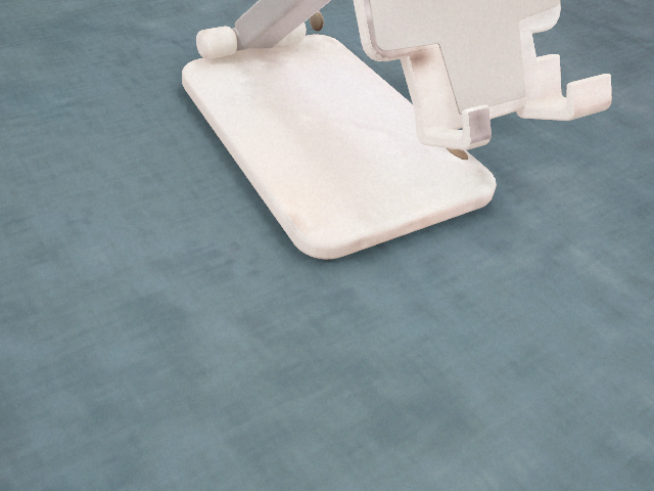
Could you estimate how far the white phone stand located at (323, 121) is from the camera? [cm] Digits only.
24.1

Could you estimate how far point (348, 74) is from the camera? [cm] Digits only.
26.6

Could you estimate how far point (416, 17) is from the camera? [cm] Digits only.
18.2

